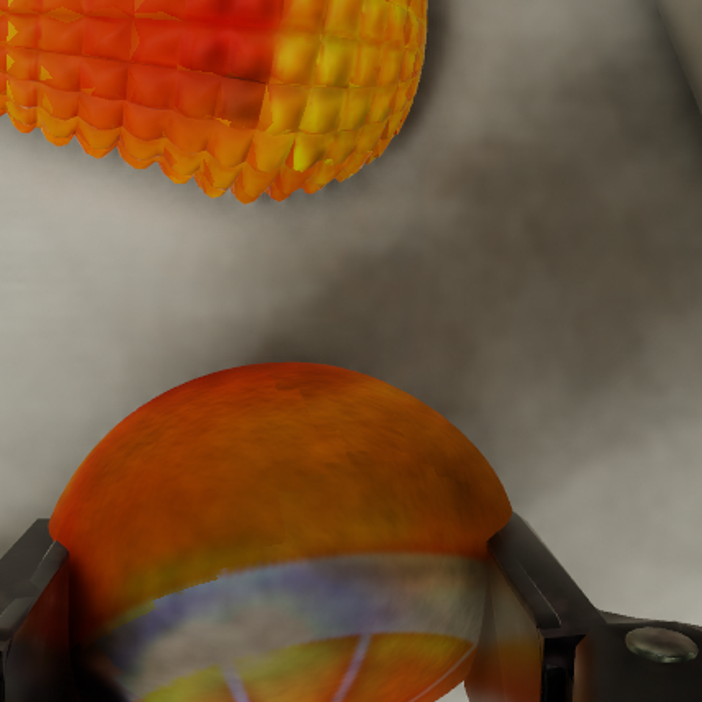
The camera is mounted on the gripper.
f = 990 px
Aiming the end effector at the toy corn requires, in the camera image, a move up.
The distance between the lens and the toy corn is 13 centimetres.
